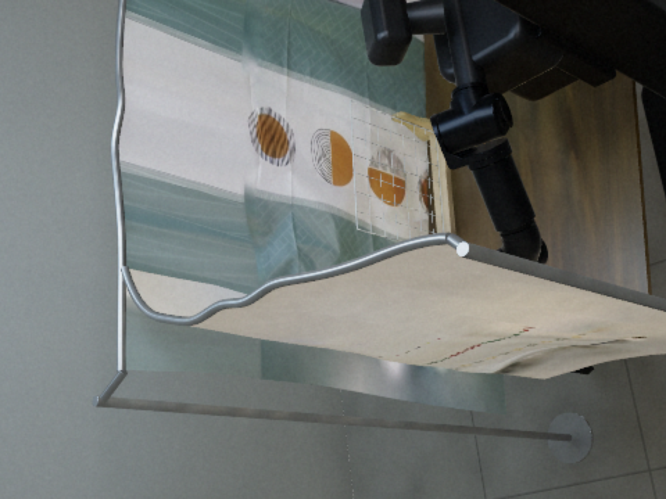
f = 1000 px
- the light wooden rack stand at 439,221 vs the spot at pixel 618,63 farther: the light wooden rack stand at 439,221
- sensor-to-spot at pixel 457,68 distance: 2.0 metres
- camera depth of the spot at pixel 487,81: 2.1 metres
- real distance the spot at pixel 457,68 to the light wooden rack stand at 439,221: 0.8 metres
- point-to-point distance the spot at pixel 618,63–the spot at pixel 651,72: 0.1 metres
